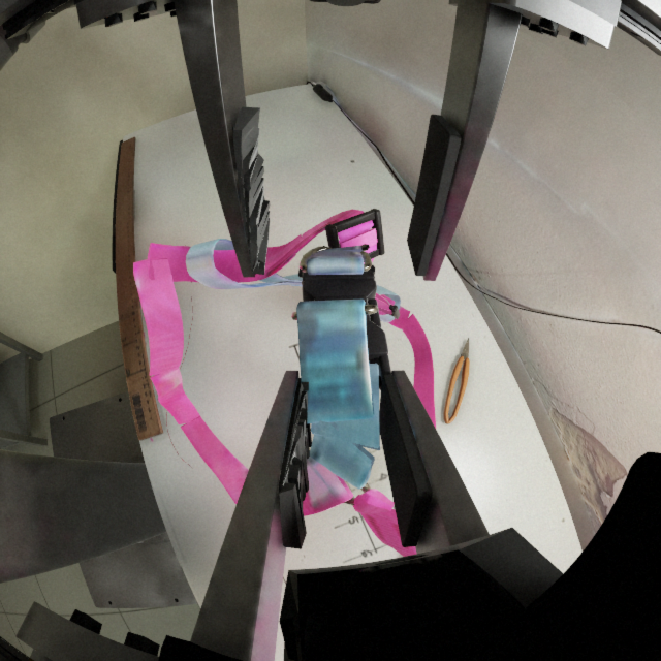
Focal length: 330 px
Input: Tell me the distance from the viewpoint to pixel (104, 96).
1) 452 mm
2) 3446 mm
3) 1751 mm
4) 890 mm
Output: 1) 452 mm
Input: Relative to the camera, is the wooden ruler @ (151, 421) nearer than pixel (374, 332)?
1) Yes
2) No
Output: 2) No
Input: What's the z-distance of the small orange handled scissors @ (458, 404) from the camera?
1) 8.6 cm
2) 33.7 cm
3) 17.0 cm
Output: 2) 33.7 cm
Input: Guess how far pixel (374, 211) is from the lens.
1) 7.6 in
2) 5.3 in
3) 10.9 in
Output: 2) 5.3 in
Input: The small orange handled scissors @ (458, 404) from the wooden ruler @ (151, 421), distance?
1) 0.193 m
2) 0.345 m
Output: 2) 0.345 m
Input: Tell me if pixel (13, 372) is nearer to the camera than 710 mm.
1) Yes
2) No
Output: 2) No
